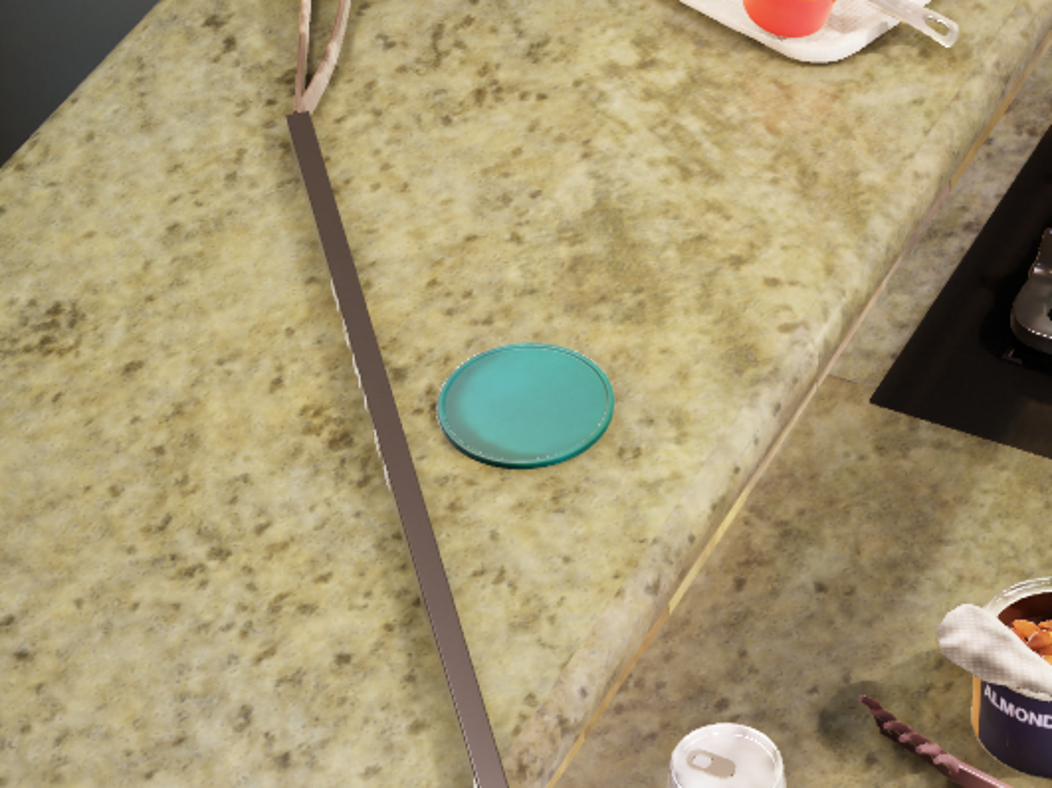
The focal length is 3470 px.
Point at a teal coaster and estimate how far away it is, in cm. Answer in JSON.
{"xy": [484, 408], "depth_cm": 179.9}
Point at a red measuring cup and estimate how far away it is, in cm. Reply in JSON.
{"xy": [779, 4], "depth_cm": 196.7}
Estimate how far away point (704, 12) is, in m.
2.023
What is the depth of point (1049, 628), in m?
1.821
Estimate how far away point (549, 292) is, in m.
1.868
